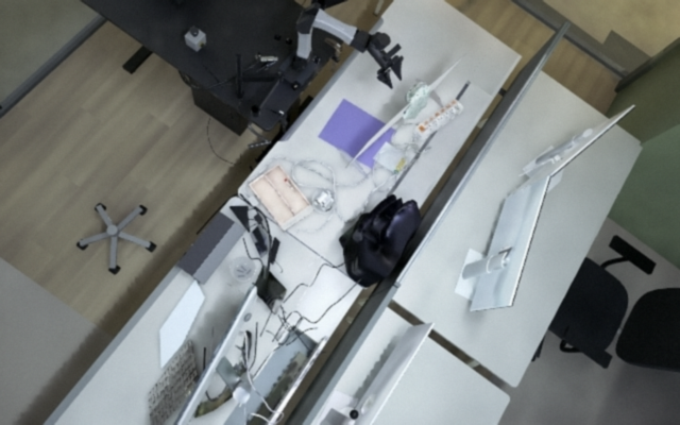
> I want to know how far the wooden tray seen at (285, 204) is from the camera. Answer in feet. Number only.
8.1
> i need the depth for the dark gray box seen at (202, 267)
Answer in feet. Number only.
7.4
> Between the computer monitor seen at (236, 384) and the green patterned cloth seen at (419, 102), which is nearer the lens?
computer monitor
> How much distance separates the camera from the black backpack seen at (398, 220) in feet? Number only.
6.7
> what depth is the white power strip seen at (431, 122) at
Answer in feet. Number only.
8.7
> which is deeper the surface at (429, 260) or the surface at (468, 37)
surface at (468, 37)
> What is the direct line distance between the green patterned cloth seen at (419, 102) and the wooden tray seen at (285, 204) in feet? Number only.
2.6
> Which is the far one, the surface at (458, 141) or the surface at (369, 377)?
surface at (458, 141)
